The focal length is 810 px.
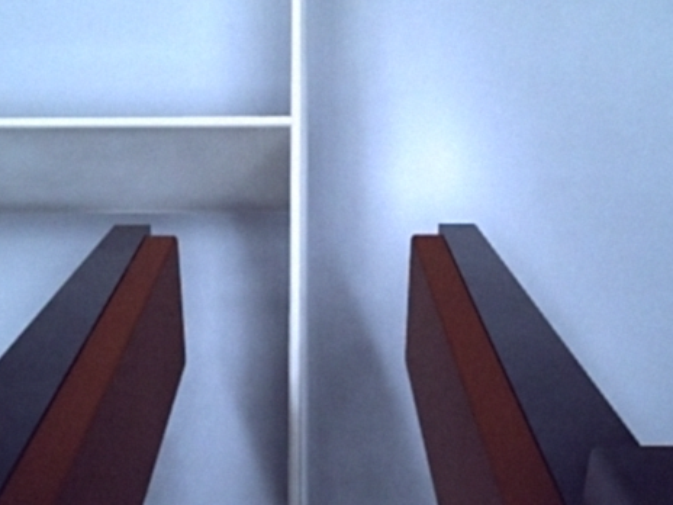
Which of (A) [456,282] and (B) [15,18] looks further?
(B) [15,18]

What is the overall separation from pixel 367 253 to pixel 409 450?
2.8cm

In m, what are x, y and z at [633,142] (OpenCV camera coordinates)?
(0.044, -0.016, 0.121)

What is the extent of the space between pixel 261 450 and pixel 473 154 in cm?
5.2

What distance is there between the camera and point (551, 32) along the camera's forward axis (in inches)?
5.04

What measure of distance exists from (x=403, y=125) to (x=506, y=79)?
0.059 feet

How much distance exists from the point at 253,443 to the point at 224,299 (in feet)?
0.066

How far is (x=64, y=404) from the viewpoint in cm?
5.1

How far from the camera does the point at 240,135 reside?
0.316ft

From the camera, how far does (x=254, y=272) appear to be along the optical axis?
0.112 metres

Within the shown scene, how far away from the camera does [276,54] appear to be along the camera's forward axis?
125mm

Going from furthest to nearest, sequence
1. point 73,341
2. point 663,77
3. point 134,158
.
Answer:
point 663,77, point 134,158, point 73,341

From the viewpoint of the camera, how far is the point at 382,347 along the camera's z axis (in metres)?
0.109

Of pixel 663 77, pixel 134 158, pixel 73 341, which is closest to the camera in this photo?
pixel 73 341

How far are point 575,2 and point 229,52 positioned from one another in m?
0.055

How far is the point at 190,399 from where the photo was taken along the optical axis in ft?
0.345

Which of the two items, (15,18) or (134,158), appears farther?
(15,18)

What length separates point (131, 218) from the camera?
115 mm

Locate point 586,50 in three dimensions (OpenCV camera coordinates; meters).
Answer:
(0.038, -0.031, 0.127)

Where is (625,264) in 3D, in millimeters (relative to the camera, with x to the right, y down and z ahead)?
(40, 2, 114)

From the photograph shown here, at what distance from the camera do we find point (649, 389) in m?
0.108

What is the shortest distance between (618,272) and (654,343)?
0.011 metres

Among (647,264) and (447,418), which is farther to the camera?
(647,264)
